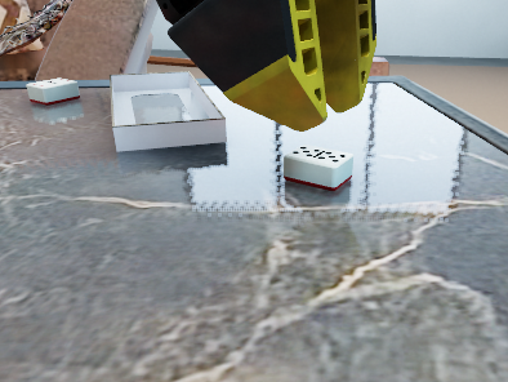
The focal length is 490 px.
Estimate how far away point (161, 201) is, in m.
0.22
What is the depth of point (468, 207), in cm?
22.1
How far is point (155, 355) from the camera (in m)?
0.13
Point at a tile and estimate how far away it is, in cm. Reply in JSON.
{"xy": [304, 168], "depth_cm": 23.4}
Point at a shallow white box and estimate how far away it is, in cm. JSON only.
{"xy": [164, 106], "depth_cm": 36.2}
